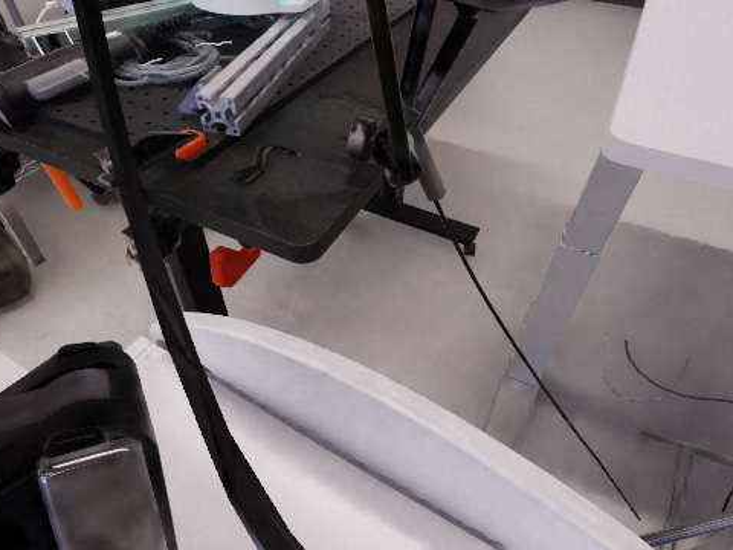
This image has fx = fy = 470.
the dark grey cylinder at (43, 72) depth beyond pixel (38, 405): 43.7 centimetres
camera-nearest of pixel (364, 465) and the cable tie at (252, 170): pixel (364, 465)
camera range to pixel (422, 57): 38.0 centimetres
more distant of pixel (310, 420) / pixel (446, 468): pixel (310, 420)
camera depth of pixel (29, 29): 56.7 centimetres
